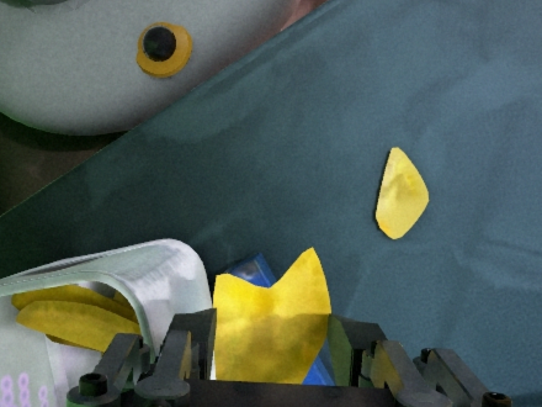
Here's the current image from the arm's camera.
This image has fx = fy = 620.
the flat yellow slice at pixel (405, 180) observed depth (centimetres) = 36.4
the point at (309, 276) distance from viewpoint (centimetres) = 22.7
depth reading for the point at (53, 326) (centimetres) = 35.6
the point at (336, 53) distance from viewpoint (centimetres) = 36.4
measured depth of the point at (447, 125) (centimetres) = 36.2
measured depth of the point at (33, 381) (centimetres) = 37.1
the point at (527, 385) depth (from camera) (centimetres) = 37.2
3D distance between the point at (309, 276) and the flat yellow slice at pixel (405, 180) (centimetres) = 15.6
